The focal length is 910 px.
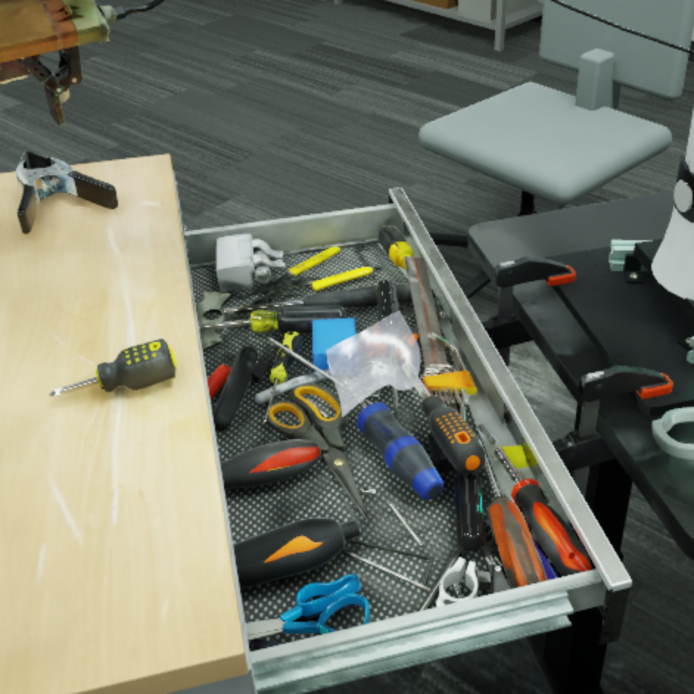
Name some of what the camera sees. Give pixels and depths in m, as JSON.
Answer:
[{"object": "black screwdriver", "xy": [304, 314], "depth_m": 0.990}, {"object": "clear plastic bag", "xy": [386, 361], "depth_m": 0.922}, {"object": "blue handled scissors", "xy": [335, 593], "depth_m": 0.698}]

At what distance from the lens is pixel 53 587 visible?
0.592m

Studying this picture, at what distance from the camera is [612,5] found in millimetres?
2109

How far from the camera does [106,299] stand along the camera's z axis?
0.853 meters

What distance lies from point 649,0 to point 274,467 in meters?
1.699

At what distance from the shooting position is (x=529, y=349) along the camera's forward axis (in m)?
2.179

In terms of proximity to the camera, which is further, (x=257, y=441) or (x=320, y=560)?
(x=257, y=441)

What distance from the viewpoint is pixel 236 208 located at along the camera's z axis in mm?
2804

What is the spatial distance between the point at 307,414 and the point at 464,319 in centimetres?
18.7

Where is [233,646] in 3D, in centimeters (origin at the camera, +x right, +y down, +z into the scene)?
(-6.7, 17.8, 54.8)

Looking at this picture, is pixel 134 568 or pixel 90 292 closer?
pixel 134 568

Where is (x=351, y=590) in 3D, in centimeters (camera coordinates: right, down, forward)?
(0.4, 18.8, 70.5)

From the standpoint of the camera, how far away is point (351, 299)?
3.378 ft

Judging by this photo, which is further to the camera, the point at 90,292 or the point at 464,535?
the point at 90,292

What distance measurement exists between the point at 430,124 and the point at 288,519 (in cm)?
156.1

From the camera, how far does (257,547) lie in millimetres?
724

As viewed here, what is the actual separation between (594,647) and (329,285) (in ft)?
2.281

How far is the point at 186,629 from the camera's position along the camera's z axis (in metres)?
0.560
